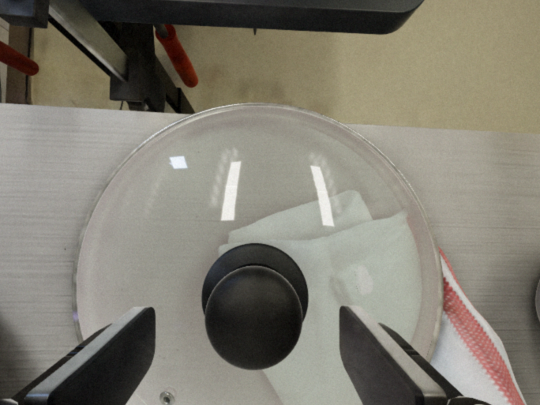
quick q: the surface at 56,174 farther from cam than the surface at 328,10?
A. No
B. Yes
B
Find the distance between the surface at 496,50 and the camera.
A. 2317 millimetres
B. 662 millimetres
C. 354 millimetres
D. 1238 millimetres
D
Distance from the surface at 509,77 to the surface at 496,50?
A. 275 millimetres
B. 181 millimetres
B
Depth-wise, which is further back, the surface at 253,274 or the surface at 484,380?
A. the surface at 253,274
B. the surface at 484,380
B
Which is the more distant of the surface at 509,77 and the surface at 534,276?
A. the surface at 534,276
B. the surface at 509,77
B
